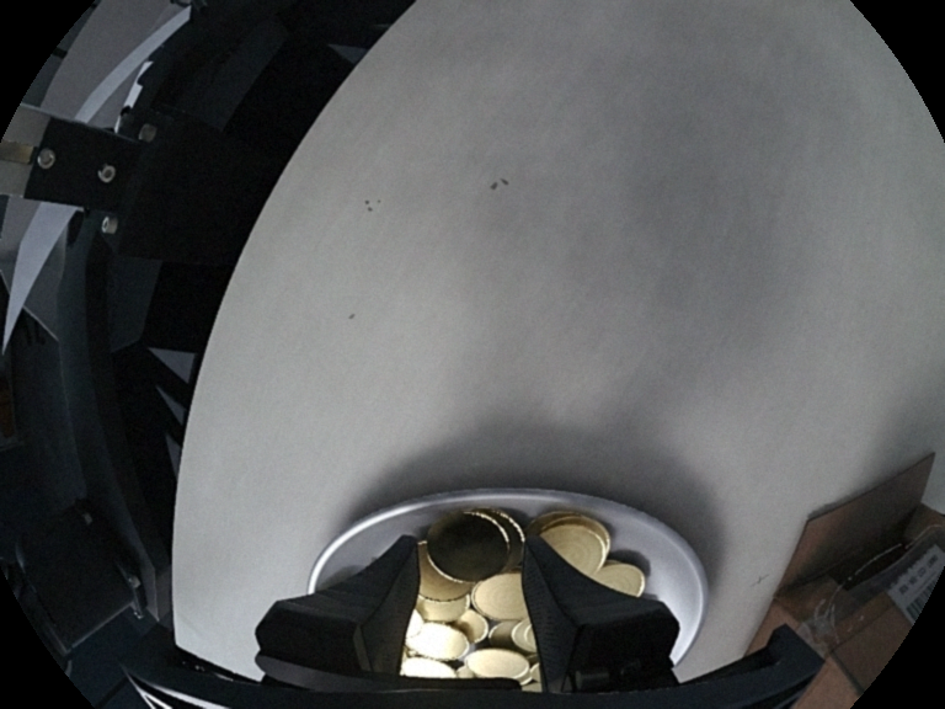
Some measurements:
the spot at column 199, row 296 left-right relation to gripper	left
jaw alignment to the spot at column 100, row 325 (mm)	246 left / 97 up
in-plane offset from the tool axis to the spot at column 436, row 600 (mm)	15 left / 30 down
the spot at column 199, row 296 vertical misalignment, end effector frame (mm)	140 up
the gold coin at column 460, row 552 from gripper fingertips (mm)	9
end effector to the spot at column 199, row 296 axial (mm)	218
